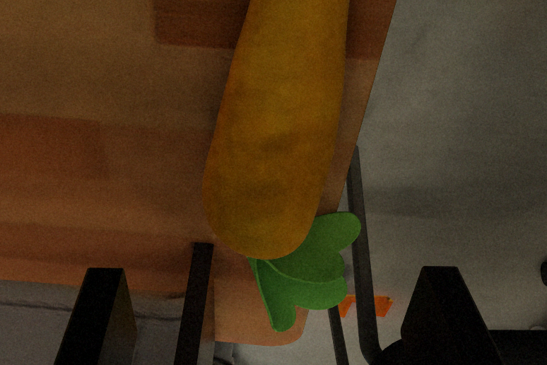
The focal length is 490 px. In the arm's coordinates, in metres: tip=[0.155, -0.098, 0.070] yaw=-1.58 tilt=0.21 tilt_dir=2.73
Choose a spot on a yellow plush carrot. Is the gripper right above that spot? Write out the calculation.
Yellow plush carrot: at (268, 100)
Where the gripper would land: (276, 163)
Error right in the image ≈ -0.003 m
Error up in the image ≈ 0.015 m
Image right, in the arm's axes = (cos(yaw), sin(yaw)) = (cos(-1.58), sin(-1.58)) = (-0.009, -1.000)
Image up, in the arm's axes = (-sin(yaw), cos(yaw)) = (1.000, -0.009)
Move = error right × image right + error up × image up = -0.003 × (-0.009, -1.000) + 0.015 × (1.000, -0.009) = (0.015, 0.003) m
Target = tip + move = (0.155, -0.098) + (0.015, 0.003) = (0.170, -0.095) m
Distance to move = √(0.015² + 0.003²) = 0.015 m
Lined up (within 0.02 m)? 0.015 < 0.02, so yes
